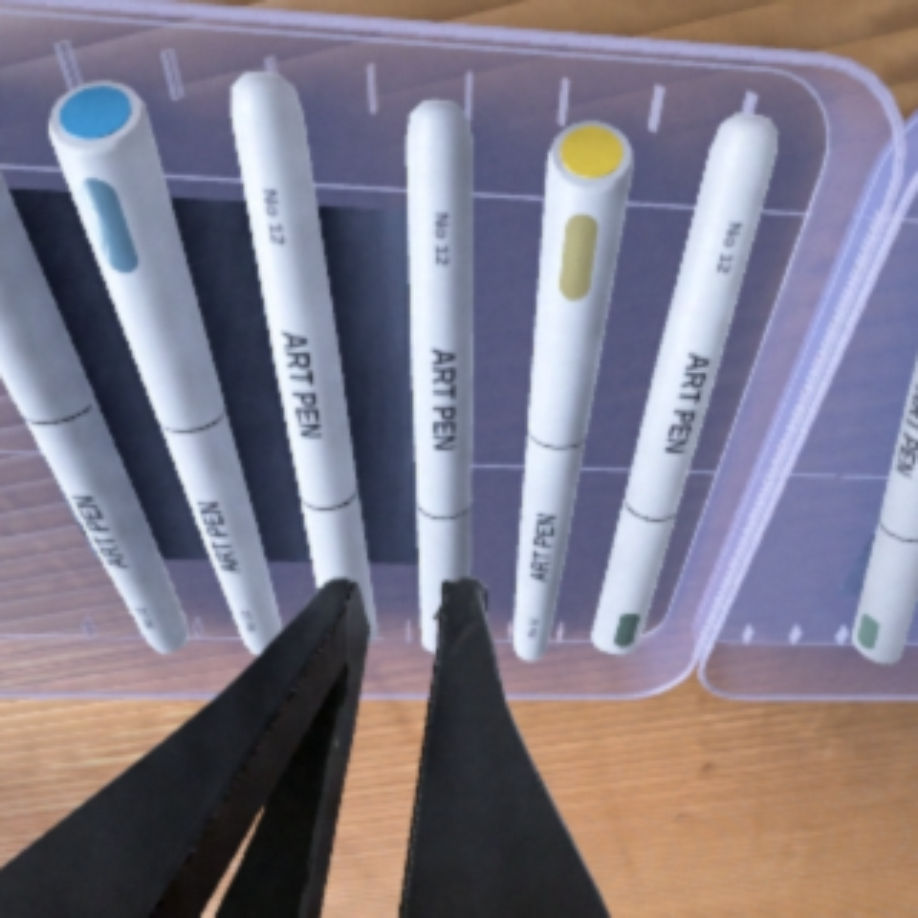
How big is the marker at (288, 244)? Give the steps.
Actual size ≈ 7.7 cm
Endpoints: (260, 71), (332, 507)
Size in pixels = √((332 - 260)² + (507 - 71)²) = 442 px
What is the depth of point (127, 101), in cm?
9.2
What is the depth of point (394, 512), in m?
0.152
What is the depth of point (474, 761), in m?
0.066
